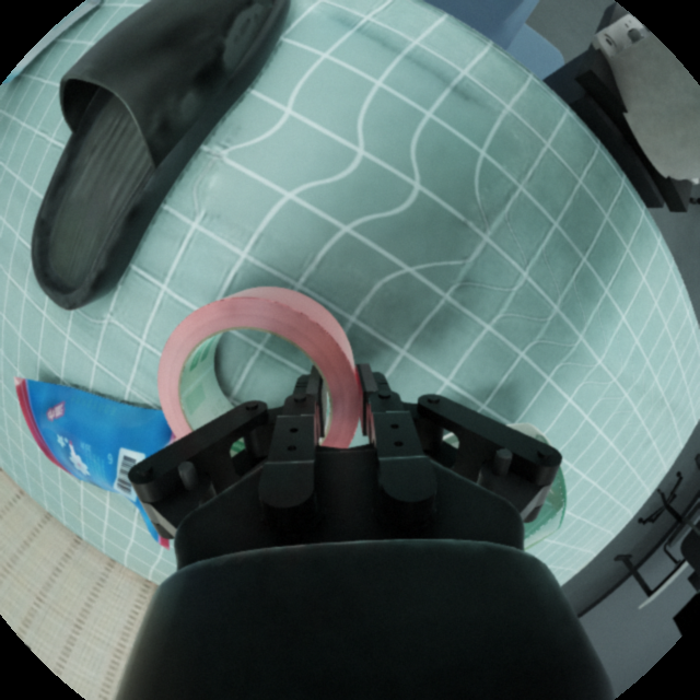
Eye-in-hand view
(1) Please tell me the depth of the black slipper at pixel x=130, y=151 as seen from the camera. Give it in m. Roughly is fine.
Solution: 0.12 m
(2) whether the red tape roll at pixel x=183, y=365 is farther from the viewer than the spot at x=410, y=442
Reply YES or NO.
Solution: YES
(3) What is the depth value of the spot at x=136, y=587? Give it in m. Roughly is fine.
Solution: 0.28 m
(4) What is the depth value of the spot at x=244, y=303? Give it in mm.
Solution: 119 mm
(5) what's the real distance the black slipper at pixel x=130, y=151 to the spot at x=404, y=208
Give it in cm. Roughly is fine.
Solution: 18 cm
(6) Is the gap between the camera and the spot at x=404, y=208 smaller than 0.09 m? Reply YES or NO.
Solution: NO
